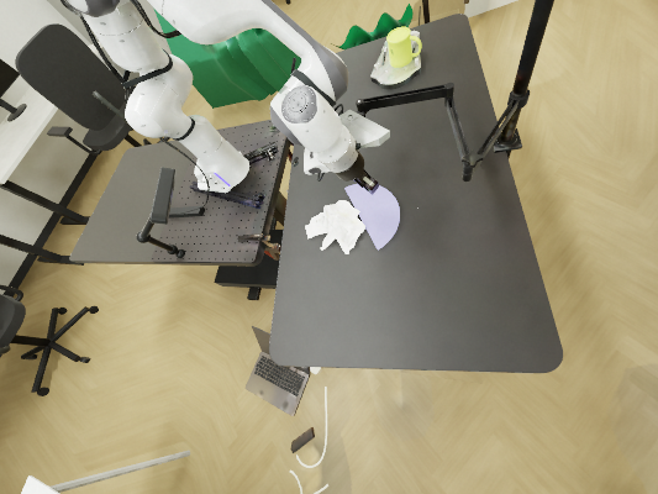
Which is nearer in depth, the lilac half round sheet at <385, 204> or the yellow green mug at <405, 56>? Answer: The nearer one is the lilac half round sheet.
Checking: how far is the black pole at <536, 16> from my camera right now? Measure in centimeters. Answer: The depth is 53.9 centimetres.
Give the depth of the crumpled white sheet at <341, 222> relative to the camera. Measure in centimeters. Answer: About 85.3 centimetres.
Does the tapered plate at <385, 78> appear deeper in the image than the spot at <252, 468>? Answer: no
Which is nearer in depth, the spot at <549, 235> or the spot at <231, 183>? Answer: The spot at <231, 183> is closest.
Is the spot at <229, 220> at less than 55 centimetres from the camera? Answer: no
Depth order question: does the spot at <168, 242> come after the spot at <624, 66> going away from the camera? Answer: no
